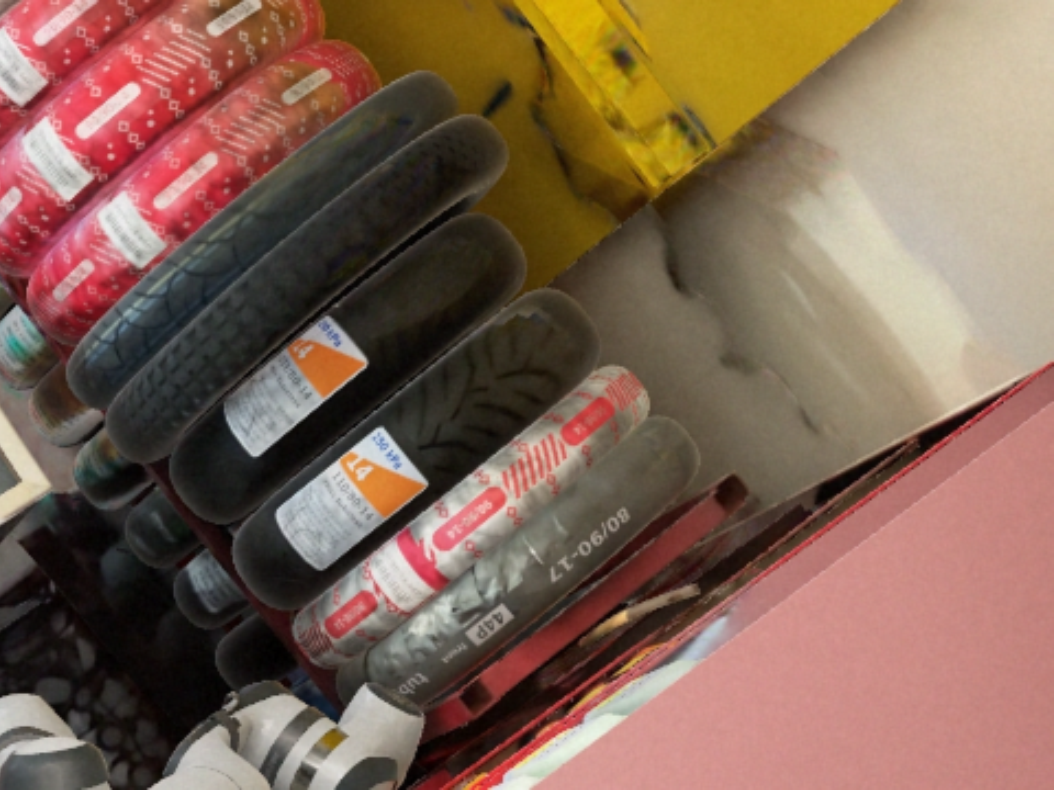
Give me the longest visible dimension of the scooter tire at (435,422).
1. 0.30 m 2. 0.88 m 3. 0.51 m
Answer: 3.
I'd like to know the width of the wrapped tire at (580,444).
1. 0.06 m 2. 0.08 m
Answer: 2.
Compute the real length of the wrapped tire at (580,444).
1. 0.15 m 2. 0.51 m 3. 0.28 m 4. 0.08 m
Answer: 2.
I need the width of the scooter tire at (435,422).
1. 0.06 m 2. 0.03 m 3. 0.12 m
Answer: 3.
